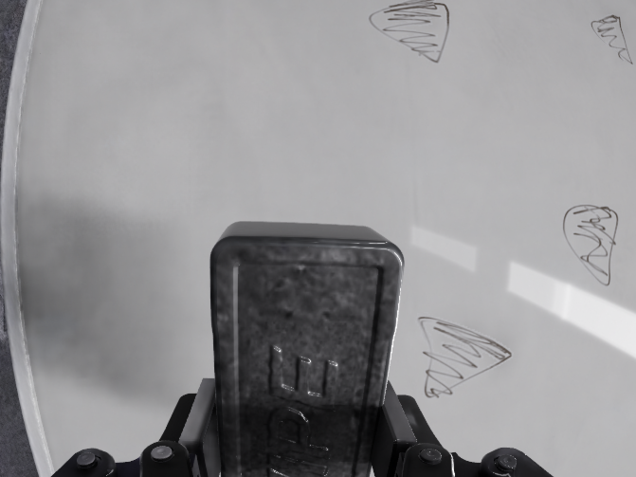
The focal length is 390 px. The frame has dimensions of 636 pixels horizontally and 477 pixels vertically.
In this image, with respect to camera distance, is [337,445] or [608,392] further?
[608,392]

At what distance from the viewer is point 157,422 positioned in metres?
0.248

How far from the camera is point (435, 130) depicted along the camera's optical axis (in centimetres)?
26.2

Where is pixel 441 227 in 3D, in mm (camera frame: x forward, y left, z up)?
(261, -85, 9)

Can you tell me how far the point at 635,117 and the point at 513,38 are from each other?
14.4 cm

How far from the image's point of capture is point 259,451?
0.104 metres

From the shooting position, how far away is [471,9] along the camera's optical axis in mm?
267

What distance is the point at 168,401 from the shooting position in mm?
249

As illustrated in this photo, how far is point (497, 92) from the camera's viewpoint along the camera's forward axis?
26.6 centimetres

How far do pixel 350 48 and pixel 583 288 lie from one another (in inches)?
10.11

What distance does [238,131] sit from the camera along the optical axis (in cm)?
25.6

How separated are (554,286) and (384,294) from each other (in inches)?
9.24

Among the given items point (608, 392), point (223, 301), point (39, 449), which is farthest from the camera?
point (608, 392)

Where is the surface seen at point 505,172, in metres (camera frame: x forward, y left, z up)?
(0.264, -0.138, 0.051)

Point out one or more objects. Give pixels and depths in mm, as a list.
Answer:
- black whiteboard eraser (312,467): 107 mm

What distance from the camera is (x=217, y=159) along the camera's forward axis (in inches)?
10.05

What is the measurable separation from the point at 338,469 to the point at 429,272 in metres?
0.173

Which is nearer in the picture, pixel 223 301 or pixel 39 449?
pixel 223 301
